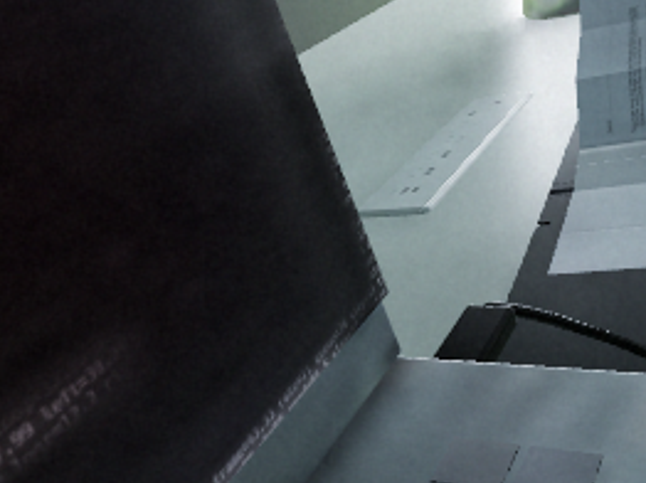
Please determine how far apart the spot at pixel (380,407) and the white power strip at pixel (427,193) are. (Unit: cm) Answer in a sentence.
They're about 51.4 centimeters apart.
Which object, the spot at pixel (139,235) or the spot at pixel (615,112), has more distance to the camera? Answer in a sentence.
That's the spot at pixel (615,112).
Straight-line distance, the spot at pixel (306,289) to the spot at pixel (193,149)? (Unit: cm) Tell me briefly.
About 4.7 centimeters, straight-line.
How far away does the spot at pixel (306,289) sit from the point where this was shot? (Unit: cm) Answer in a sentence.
It's about 20.2 centimeters away.
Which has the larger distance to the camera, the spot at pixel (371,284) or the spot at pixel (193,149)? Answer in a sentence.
It would be the spot at pixel (371,284).
